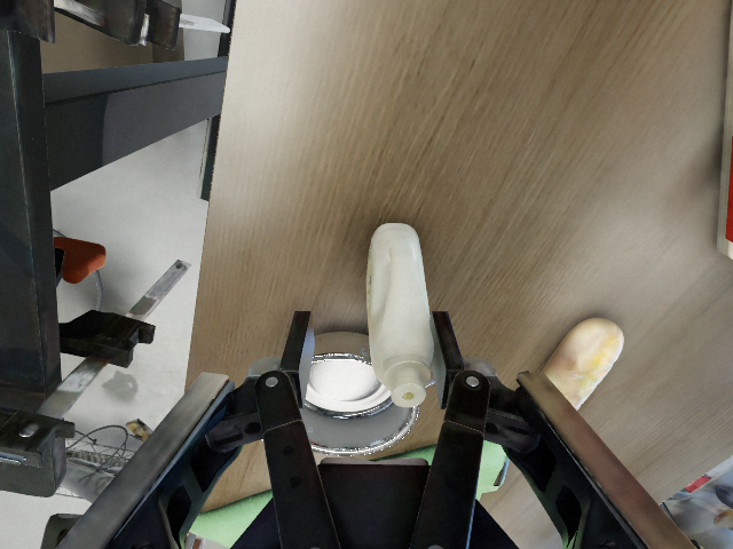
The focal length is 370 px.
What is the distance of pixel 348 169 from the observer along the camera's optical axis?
190 mm

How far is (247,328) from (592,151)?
0.732 feet

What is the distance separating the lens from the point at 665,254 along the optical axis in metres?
0.21

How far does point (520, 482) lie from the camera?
33.9cm

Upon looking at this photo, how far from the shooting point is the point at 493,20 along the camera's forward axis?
6.14 inches

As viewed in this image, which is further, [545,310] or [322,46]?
[545,310]

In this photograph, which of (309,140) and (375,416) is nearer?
(309,140)

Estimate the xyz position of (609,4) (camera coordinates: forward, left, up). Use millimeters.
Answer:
(153, -100, 111)

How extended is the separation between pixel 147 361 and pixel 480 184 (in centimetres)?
136.9

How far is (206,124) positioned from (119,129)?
1.683 feet

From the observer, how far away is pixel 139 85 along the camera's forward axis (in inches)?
15.75

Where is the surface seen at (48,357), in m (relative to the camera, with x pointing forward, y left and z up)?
(0.264, 0.226, -0.059)

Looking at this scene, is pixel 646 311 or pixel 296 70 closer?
pixel 296 70

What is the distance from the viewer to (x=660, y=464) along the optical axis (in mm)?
323

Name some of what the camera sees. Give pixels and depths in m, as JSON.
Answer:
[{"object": "cream detergent bottle", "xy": [389, 301], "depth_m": 0.152}, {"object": "toy loaf", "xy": [574, 366], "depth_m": 0.234}]

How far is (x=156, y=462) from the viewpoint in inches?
3.79

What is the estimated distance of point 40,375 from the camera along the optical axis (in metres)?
0.27

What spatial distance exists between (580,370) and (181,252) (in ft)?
3.38
